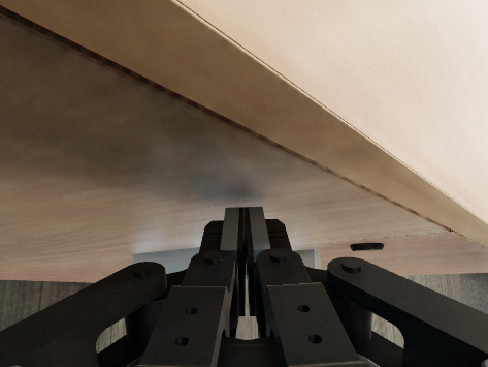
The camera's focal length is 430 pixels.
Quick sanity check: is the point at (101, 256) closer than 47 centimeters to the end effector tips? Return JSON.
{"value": true}
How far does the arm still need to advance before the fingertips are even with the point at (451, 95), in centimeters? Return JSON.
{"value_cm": 6.3}
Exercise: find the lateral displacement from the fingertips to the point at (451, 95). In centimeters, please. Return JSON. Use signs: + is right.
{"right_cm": 9.7}
